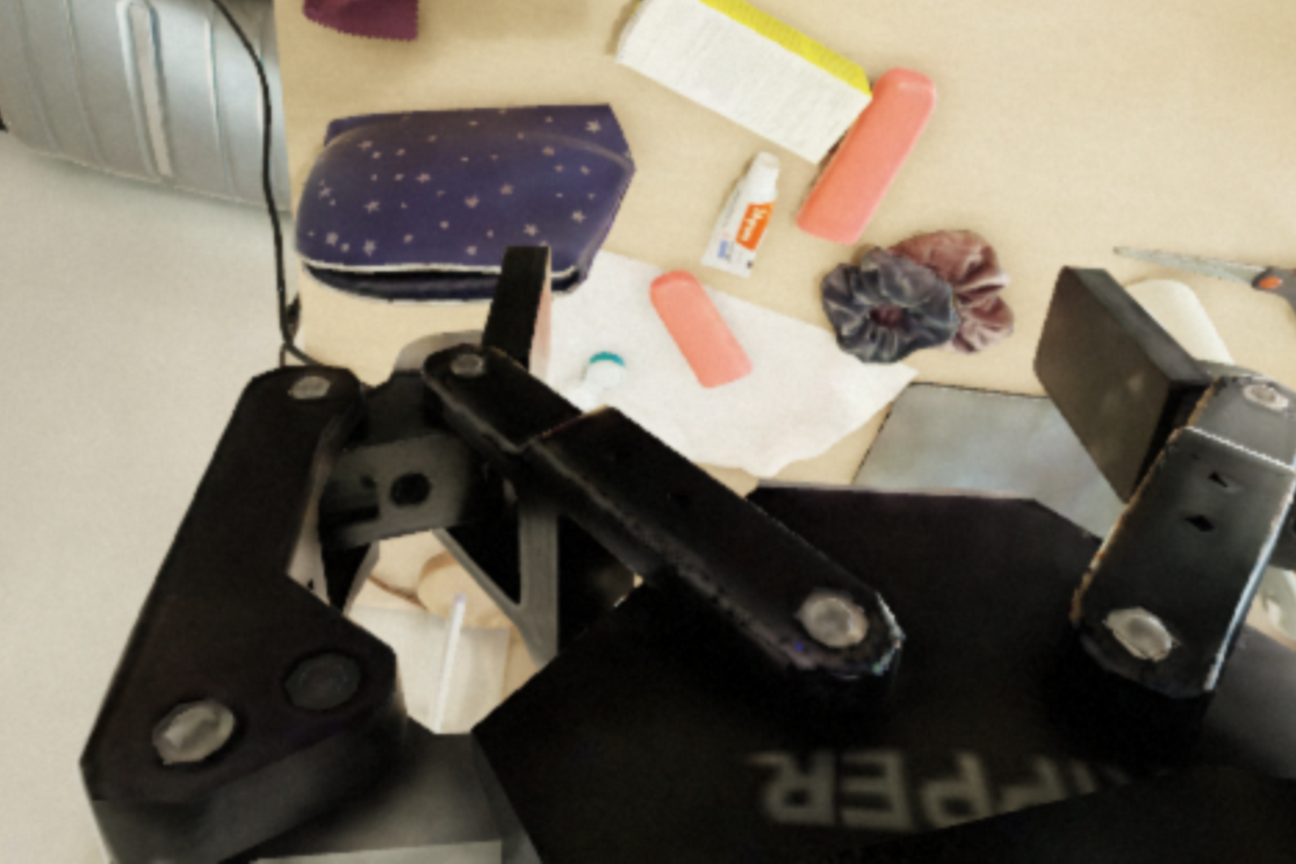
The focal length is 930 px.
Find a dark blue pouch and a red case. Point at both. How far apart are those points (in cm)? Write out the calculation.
Dark blue pouch: at (541, 173), depth ≈ 50.4 cm
Red case: at (679, 319), depth ≈ 64.6 cm
Difference across the image ≈ 11.9 cm
Depth difference = 64.6 − 50.4 = 14.2 cm
Straight-line distance = √(difference across the image² + depth difference²) = √(11.9² + 14.2²) = 18.5 cm
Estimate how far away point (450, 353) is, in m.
0.118
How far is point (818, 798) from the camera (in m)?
0.068
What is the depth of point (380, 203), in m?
0.501
